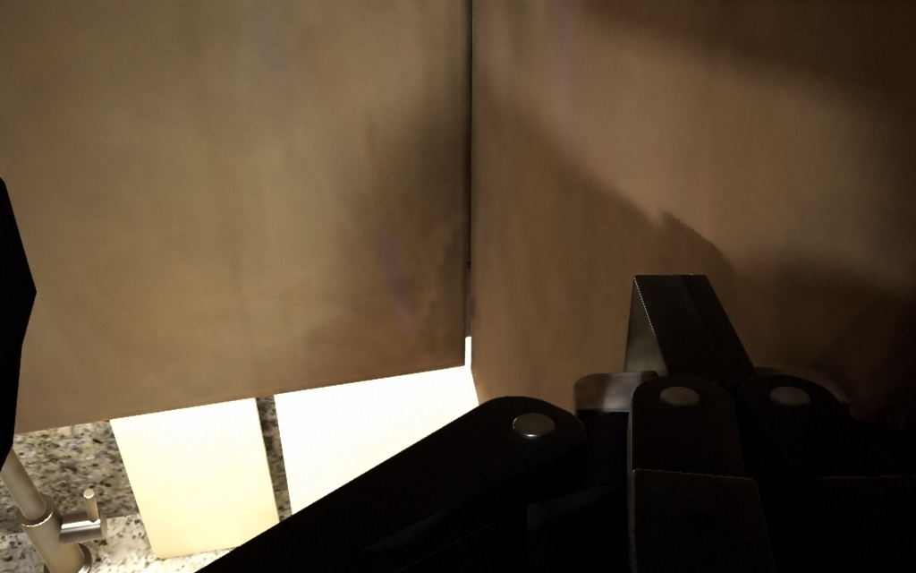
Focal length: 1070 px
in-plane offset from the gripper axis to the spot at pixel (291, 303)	left: 0.119 m and down: 0.142 m
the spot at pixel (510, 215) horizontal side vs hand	left
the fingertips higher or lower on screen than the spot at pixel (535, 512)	higher
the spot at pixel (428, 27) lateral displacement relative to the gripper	left: 0.049 m
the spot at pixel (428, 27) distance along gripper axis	0.263 m
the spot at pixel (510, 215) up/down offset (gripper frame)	down: 0.056 m
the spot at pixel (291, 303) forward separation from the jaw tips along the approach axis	0.313 m
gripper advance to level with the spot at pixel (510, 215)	0.207 m
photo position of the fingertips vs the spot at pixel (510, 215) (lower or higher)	lower
